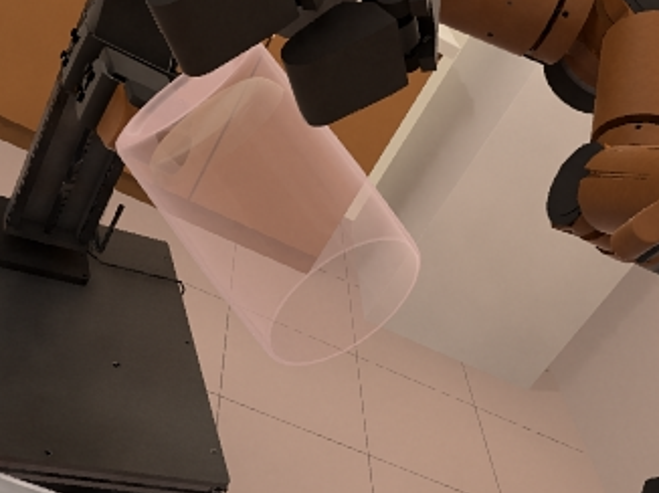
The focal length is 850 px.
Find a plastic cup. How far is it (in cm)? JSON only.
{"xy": [342, 255], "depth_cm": 24.2}
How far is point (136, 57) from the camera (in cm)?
32.6
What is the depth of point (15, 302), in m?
1.317
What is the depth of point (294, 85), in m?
0.229
